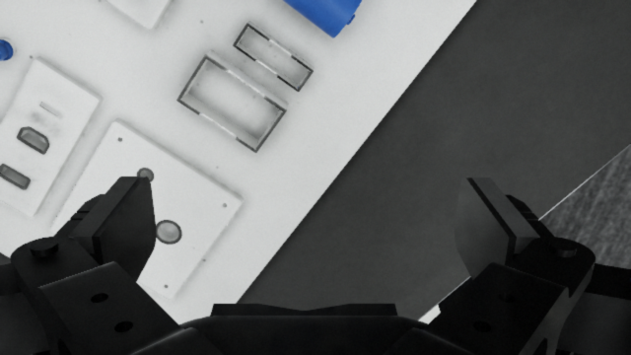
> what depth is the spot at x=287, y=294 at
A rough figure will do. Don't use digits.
Forty-five centimetres
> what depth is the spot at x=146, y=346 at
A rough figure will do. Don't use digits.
Seven centimetres
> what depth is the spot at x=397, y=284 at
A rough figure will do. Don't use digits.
Forty-five centimetres
